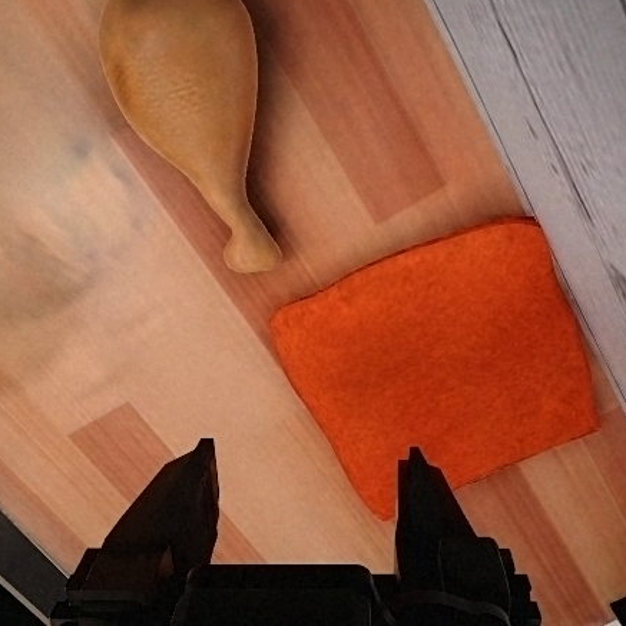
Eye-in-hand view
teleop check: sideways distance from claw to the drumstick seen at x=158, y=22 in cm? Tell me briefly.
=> Looks like 3.8 centimetres left.
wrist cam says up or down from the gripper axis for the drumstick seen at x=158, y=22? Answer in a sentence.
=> The answer is up.
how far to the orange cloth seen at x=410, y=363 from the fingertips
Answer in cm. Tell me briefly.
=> Estimated at 7.2 centimetres.
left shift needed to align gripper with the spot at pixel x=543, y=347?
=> nope
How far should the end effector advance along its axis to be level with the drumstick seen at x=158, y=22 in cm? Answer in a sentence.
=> The drumstick seen at x=158, y=22 is 3.8 centimetres ahead.
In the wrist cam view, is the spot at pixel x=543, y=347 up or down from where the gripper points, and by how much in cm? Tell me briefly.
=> Target offset 0.5 centimetres up.
